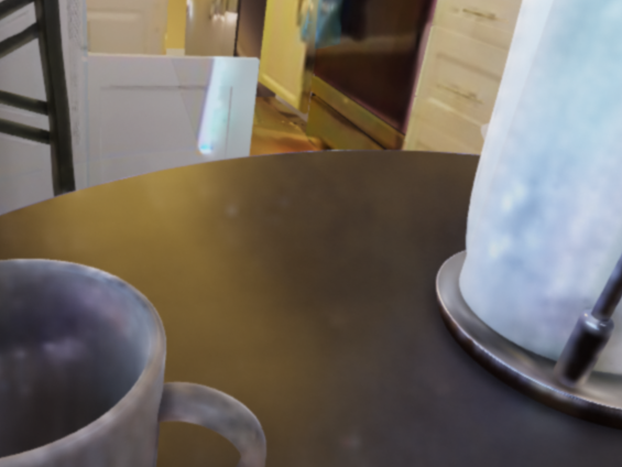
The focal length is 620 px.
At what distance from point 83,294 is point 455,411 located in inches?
8.04

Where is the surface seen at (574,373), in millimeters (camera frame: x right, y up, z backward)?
(132, -71, -320)

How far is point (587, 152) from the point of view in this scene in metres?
0.305

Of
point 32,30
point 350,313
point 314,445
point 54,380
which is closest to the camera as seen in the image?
point 54,380

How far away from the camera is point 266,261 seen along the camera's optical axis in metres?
0.423

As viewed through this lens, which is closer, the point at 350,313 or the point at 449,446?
the point at 449,446

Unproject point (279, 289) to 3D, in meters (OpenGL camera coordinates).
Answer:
(-0.021, -0.036, -0.395)

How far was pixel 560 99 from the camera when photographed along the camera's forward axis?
311 mm

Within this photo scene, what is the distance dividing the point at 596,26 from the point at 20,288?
26.9cm

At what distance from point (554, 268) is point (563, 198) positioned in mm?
37

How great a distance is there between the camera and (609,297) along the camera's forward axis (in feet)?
0.993

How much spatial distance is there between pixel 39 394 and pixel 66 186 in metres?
0.806

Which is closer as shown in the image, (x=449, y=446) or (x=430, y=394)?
(x=449, y=446)

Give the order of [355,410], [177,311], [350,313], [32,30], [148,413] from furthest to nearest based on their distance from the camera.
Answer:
[32,30]
[350,313]
[177,311]
[355,410]
[148,413]

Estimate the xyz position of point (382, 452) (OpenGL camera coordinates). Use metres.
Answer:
(0.033, -0.102, -0.288)

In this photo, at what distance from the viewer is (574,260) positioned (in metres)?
0.322

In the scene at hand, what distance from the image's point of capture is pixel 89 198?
1.534 ft

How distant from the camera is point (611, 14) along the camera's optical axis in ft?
0.941

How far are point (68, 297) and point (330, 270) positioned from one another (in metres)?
0.243

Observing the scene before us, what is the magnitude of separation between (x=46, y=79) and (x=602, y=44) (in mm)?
826

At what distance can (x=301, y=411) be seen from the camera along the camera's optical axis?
303 mm

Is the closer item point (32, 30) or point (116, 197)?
point (116, 197)

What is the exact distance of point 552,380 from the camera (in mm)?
331
